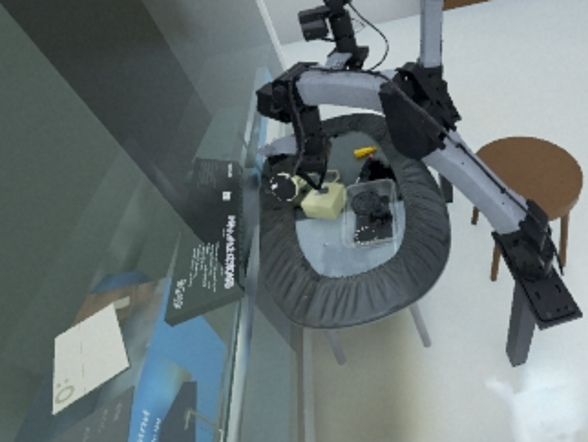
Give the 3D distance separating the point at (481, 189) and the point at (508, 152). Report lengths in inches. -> 22.7 inches
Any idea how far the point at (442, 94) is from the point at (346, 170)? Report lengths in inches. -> 14.9 inches
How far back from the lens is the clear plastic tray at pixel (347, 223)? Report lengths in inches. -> 33.6 inches
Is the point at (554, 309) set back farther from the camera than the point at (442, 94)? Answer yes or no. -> no
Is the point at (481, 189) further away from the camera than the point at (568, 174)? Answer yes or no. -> no
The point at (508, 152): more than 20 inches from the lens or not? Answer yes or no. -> yes
